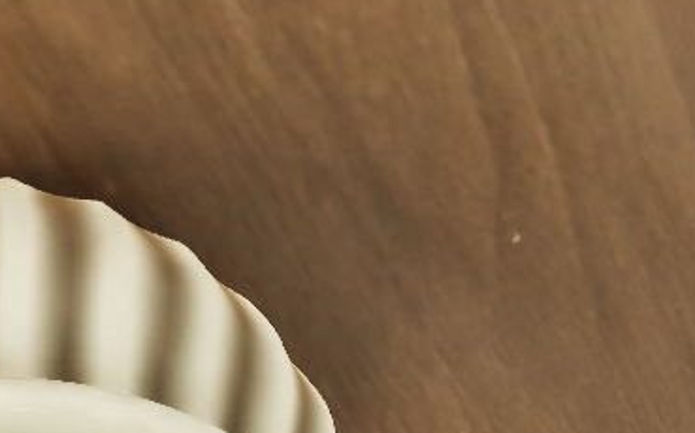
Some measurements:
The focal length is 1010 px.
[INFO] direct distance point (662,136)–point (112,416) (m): 0.139
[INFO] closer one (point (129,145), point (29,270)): point (29,270)
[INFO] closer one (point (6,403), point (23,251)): point (6,403)
